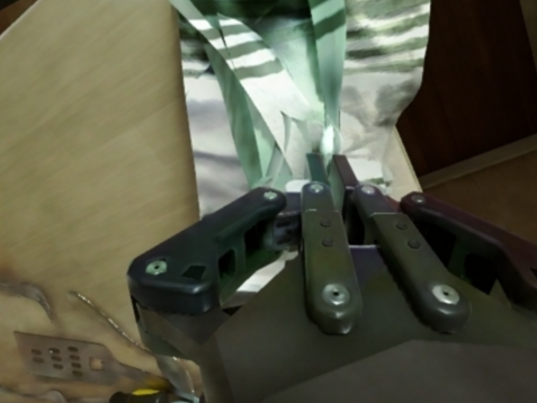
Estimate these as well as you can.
The Euclidean distance from the gripper fingertips to the metal utensil at 33,289 is 16.8 inches.
